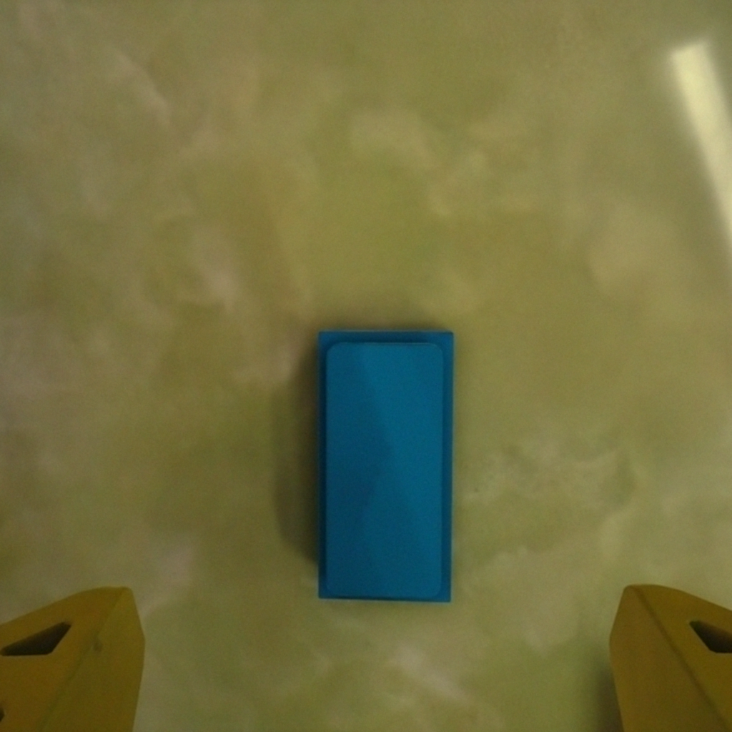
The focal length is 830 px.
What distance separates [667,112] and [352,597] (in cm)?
14.0

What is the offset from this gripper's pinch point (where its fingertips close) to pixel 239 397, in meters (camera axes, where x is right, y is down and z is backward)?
(-0.035, -0.022, -0.115)

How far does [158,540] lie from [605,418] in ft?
0.396

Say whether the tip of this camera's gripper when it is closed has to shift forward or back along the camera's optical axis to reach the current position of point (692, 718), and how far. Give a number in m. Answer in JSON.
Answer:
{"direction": "back", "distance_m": 0.023}

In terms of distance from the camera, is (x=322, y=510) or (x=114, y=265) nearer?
(x=322, y=510)

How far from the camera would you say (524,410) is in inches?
8.34

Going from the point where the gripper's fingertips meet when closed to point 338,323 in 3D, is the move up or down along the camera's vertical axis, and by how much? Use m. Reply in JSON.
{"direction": "up", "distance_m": 0.041}

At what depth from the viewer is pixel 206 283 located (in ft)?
0.710

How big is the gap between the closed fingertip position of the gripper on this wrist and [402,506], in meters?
0.088

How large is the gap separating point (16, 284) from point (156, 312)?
0.039 meters

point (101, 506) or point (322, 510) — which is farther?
point (101, 506)

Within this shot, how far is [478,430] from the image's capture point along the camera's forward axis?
0.213 m

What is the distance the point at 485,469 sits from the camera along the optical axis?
0.700 feet

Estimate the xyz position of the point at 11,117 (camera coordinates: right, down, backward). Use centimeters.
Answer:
(-9.2, -6.5, -21.8)

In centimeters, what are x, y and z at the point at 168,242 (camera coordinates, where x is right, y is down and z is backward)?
(-5.1, -3.2, -21.7)

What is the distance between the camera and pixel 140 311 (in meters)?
0.218

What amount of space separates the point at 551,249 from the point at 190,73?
10.2cm

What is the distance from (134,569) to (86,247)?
0.282ft

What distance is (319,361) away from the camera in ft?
0.641

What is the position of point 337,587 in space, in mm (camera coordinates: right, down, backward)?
(-7, 51, -193)

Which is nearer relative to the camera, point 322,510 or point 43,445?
point 322,510

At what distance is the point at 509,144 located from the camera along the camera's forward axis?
0.208 meters

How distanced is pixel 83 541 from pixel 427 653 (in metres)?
0.096

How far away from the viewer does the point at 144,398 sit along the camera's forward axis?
0.220 metres

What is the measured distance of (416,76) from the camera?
0.209 metres
